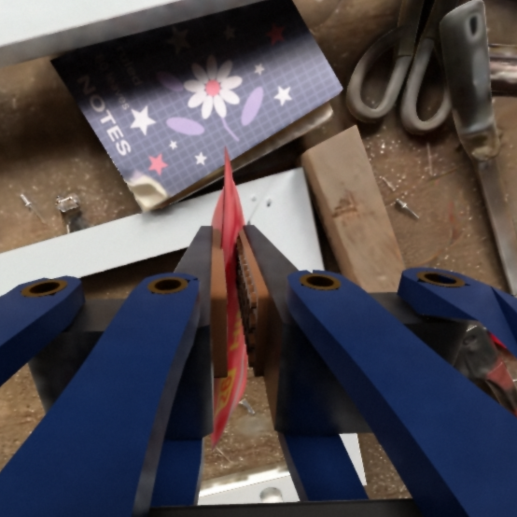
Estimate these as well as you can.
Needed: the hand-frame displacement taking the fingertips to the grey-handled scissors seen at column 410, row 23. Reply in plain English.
17.3 cm right, 14.7 cm up and 21.9 cm forward in the hand's frame.

